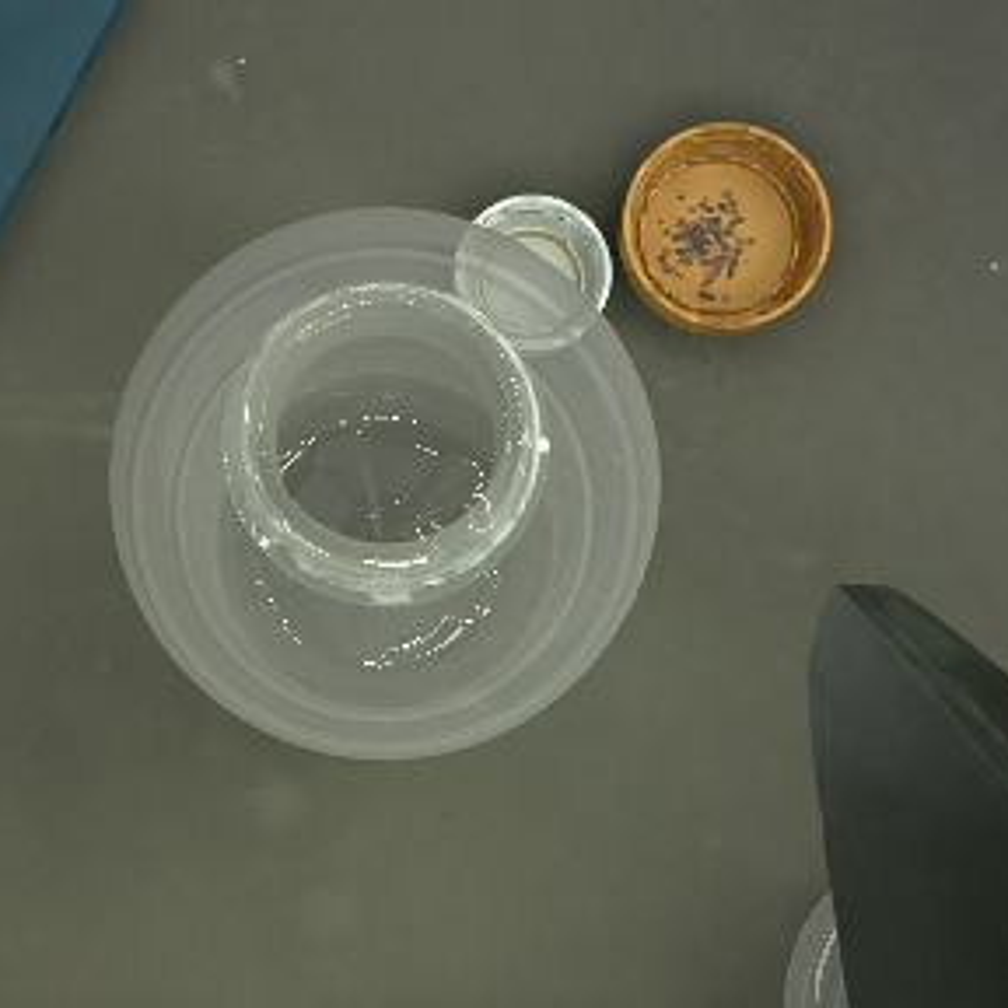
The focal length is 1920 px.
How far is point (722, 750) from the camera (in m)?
0.377
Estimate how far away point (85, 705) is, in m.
0.378
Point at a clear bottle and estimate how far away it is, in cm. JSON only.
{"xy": [442, 442], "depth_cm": 38.0}
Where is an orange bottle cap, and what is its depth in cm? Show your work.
Position in the image: (691, 218)
Edge pixels: (647, 305), (799, 154)
Apparent size = √((799 - 647)² + (305 - 154)²) = 214 px
Physical size ≈ 4.2 cm
Distance = focal length × physical size / apparent size = 1920 × 4.2 / 214 = 37.7 cm
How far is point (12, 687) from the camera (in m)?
0.378
